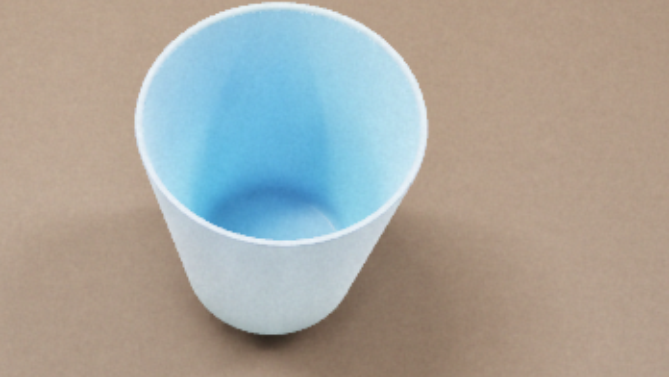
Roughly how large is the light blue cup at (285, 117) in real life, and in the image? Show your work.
Real size ≈ 8.7 cm
Opposite edges: (188, 280), (346, 17)
Size in pixels = √((346 − 188)² + (280 − 17)²) = 307 px
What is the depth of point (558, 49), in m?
0.39
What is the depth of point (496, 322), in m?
0.34
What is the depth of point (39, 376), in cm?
33.5
